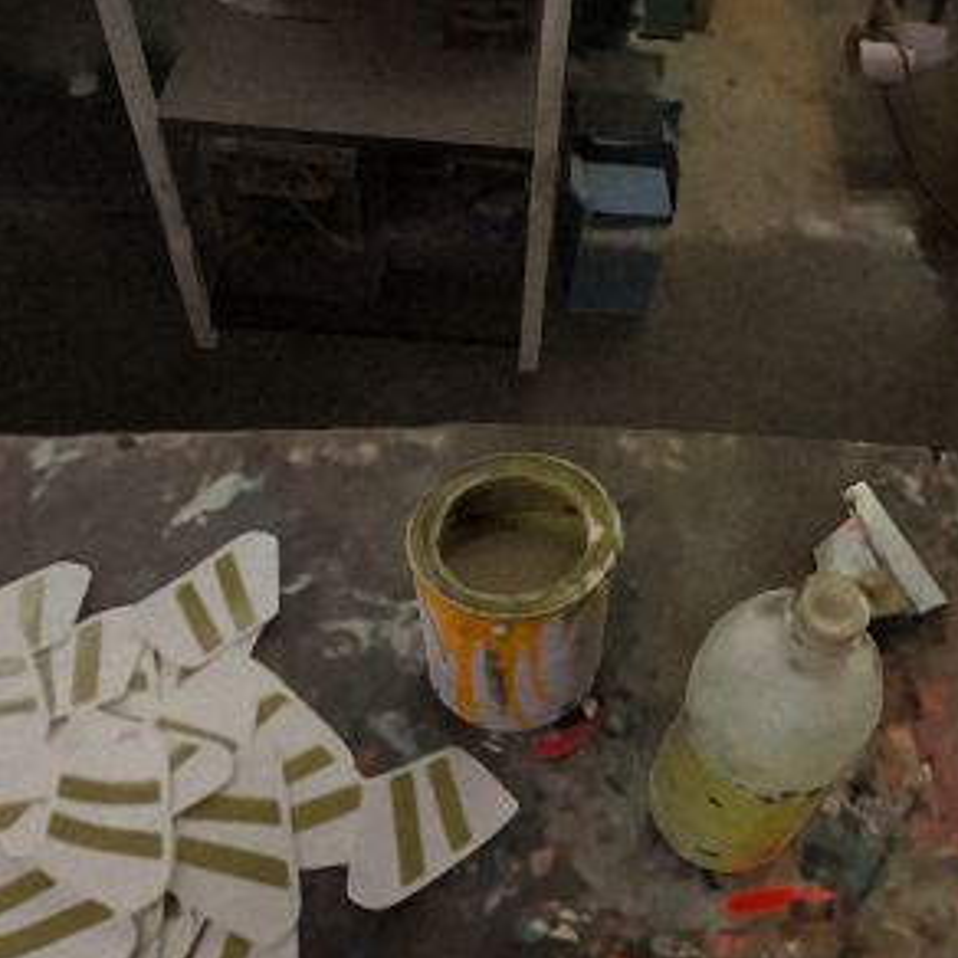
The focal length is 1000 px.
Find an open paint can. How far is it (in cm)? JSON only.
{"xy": [490, 549], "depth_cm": 62.3}
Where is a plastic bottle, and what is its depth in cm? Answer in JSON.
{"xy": [772, 697], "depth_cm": 44.1}
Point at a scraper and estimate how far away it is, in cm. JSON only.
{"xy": [923, 598], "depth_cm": 69.2}
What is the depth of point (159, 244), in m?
2.038
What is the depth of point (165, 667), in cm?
61.4
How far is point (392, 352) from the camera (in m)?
1.921
